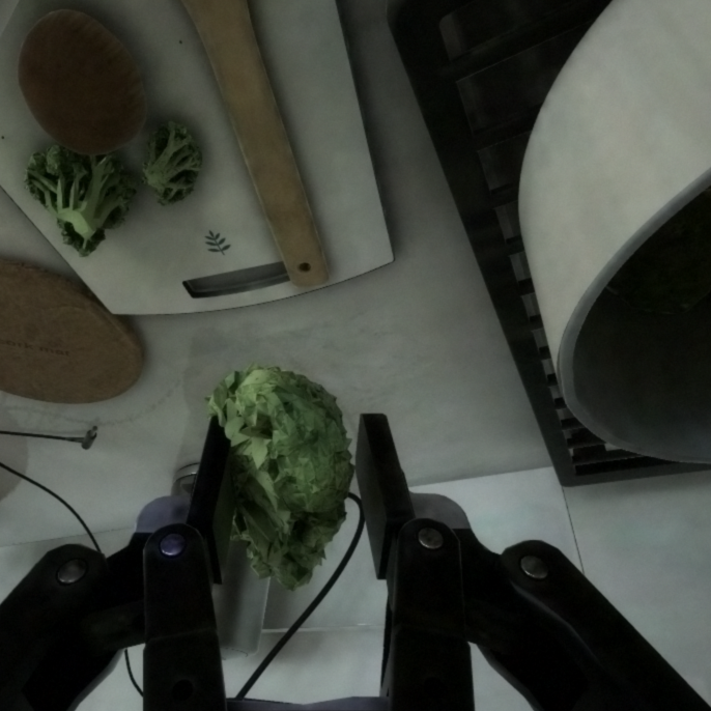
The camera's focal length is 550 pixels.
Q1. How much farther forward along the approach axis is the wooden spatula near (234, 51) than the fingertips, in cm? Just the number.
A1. 16.6

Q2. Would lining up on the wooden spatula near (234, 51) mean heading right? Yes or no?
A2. no

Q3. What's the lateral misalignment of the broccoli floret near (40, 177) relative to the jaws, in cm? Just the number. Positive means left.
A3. +13.4

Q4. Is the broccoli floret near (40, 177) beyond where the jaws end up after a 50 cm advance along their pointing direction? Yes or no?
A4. no

